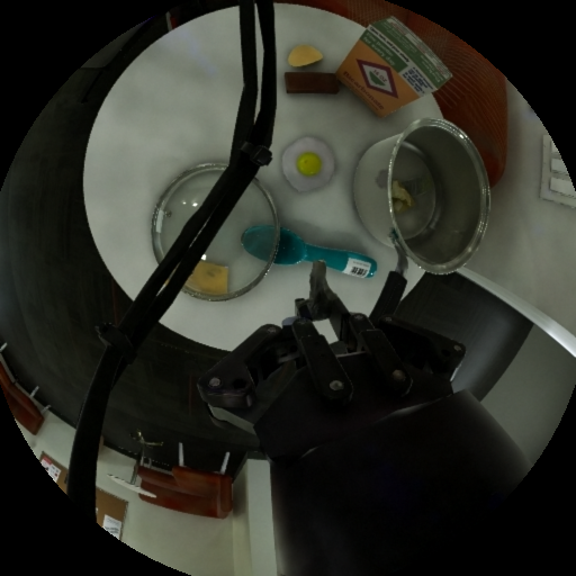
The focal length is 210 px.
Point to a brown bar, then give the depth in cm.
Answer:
(300, 84), 17.0 cm

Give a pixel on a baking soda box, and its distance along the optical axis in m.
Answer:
[390, 78], 0.120 m

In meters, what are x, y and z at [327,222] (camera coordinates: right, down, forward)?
(0.052, -0.085, 0.258)

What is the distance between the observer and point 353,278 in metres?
0.29

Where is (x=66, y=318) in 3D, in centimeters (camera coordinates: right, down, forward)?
(-178.1, 24.9, 99.0)

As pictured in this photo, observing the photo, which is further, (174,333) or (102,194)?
(174,333)

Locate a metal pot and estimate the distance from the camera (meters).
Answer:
(450,235), 0.230 meters

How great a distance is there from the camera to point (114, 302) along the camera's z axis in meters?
1.00

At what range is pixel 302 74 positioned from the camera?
0.16 m

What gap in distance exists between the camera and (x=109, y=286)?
95.3 cm

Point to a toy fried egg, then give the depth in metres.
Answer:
[299,160], 0.215 metres

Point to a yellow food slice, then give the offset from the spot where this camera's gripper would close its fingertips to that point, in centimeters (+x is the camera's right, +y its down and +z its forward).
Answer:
(305, 53), offset (-0.1, -32.2, -2.1)

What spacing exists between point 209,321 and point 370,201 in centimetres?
27.1

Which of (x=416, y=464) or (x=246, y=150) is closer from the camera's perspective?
(x=416, y=464)

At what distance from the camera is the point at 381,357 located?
7.9cm

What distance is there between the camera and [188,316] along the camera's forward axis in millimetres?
291

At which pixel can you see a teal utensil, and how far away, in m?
[289, 253], 0.259 m

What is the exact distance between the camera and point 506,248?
23.1 centimetres

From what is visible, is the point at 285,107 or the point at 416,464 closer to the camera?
the point at 416,464

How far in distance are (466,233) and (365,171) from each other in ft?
0.54

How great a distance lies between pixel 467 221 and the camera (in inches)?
8.01

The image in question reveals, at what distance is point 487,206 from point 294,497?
1.081 feet

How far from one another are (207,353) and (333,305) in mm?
1248
